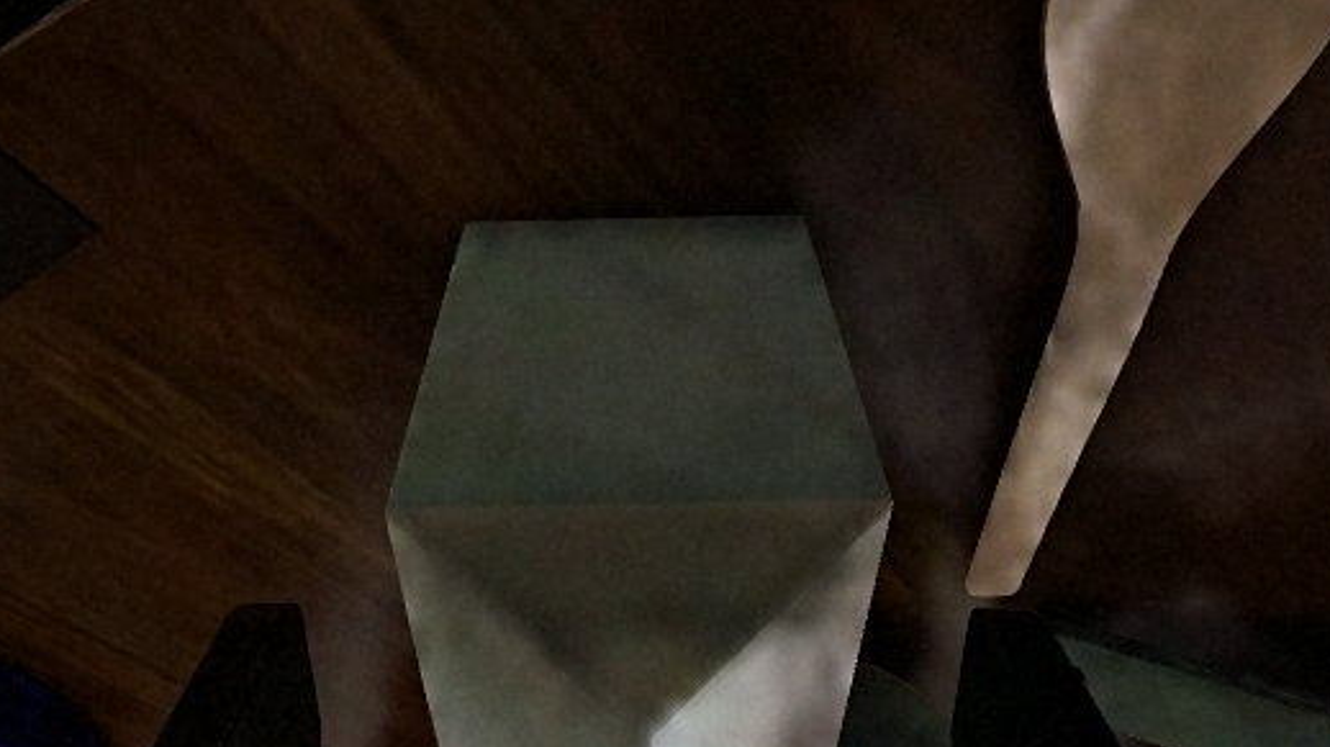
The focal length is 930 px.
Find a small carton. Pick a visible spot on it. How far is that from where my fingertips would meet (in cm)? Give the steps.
Where the fingertips would meet: at (632, 622), depth ≈ 10.6 cm
Small carton: at (553, 460), depth ≈ 9.7 cm
Forward = object depth - fingertip depth = 9.7 - 10.6 = -0.9 cm
Right of the fingertips ≈ -0.8 cm
Down from the fingertips ≈ -2.1 cm
Distance = √(forward² + right² + down²) = √((-0.9)² + (-0.8)² + (-2.1)²) = 2.4 cm
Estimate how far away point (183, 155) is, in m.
0.131
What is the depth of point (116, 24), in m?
0.120
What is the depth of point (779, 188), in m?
0.134
